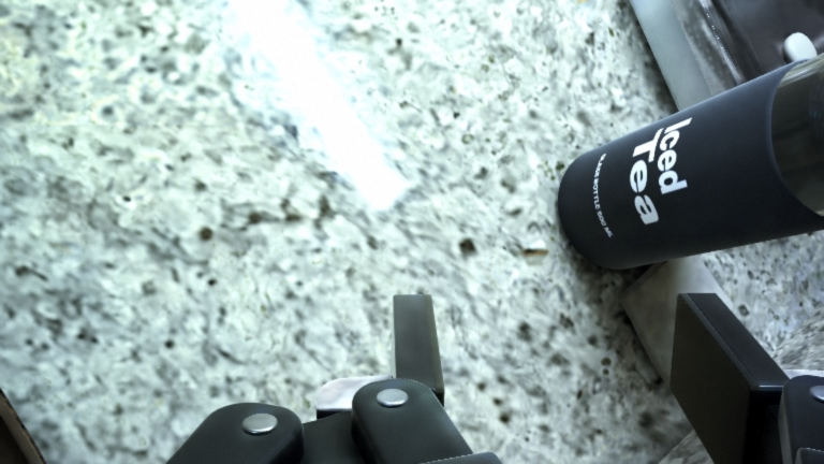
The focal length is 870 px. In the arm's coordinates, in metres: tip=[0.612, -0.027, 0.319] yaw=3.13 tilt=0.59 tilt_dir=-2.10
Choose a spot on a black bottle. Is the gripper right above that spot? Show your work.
Black bottle: at (732, 142)
Where the gripper would land: (285, 358)
Offset right in the image ≈ 0.154 m
Offset up in the image ≈ 0.084 m
Image right, in the arm's axes = (cos(yaw), sin(yaw)) = (cos(3.13), sin(3.13)) = (-1.000, 0.012)
Image up, in the arm's axes = (-sin(yaw), cos(yaw)) = (-0.012, -1.000)
Move = offset right × image right + offset up × image up = 0.154 × (-1.000, 0.012) + 0.084 × (-0.012, -1.000) = (-0.155, -0.082) m
Goal = tip + move = (0.612, -0.027) + (-0.155, -0.082) = (0.457, -0.109) m
Distance to move = √((-0.155)² + (-0.082)²) = 0.175 m
Lined up (within 0.02 m)? 0.175 ≥ 0.02, so no
